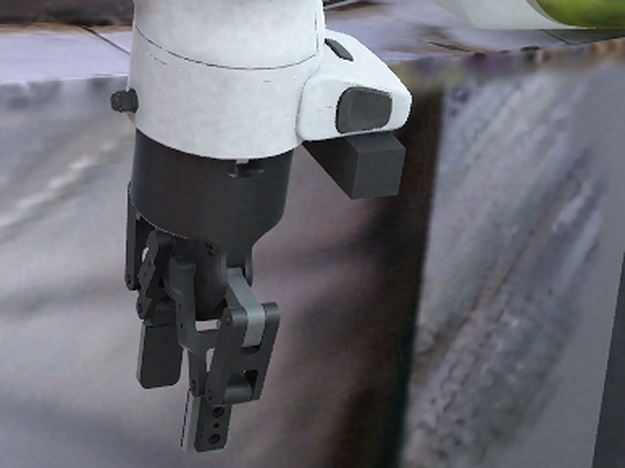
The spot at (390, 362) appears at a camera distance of 1.46 m.
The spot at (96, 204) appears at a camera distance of 1.29 m.
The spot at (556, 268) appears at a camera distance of 1.51 m.
